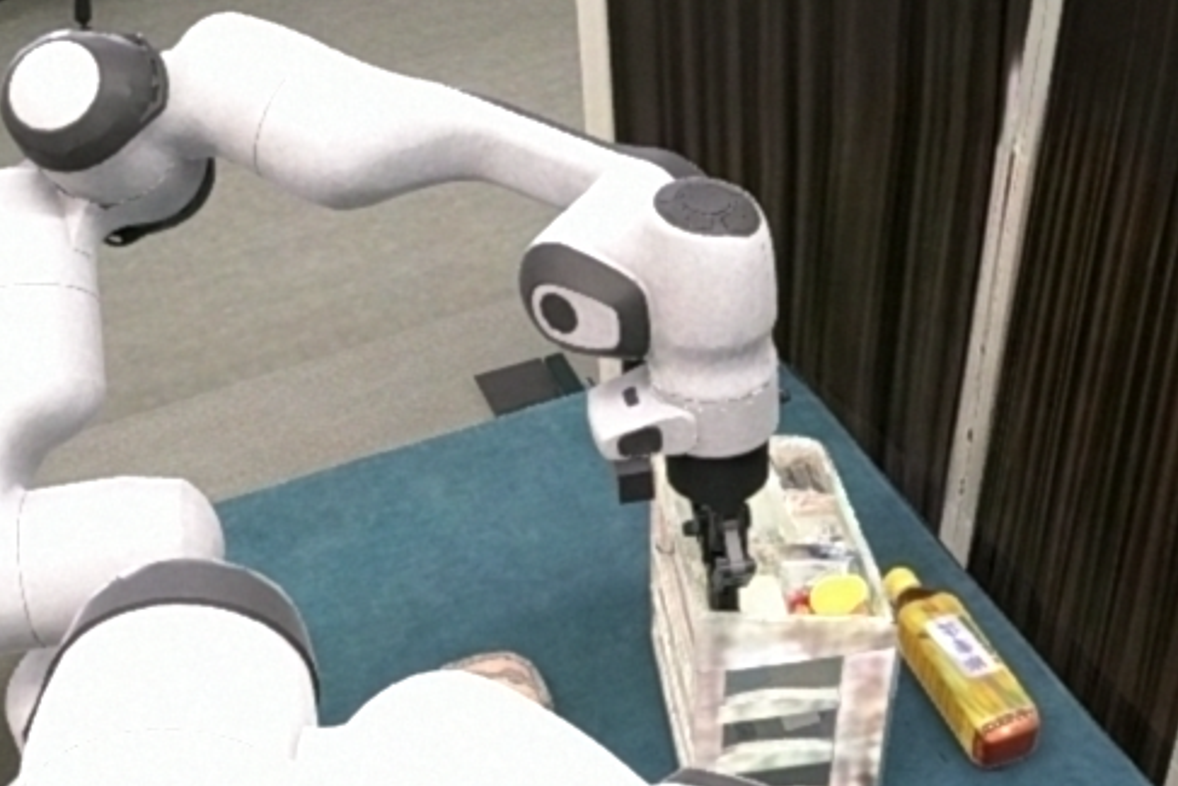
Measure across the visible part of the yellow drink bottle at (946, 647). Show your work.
Actual size ≈ 18.1 cm
Edges: (905, 585), (1020, 758)
Size in the image = √((1020 - 905)² + (758 - 585)²) = 208 px
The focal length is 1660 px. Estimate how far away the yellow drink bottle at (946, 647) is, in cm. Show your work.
Distance = focal length × actual size / size in the image = 1660 × 18.1 / 208 = 144.5 cm
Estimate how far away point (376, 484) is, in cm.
172.4
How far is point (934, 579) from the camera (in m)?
1.555
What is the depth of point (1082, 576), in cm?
188.6
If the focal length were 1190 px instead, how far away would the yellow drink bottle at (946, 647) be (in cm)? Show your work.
Distance = focal length × actual size / size in the image = 1190 × 18.1 / 208 = 103.6 cm
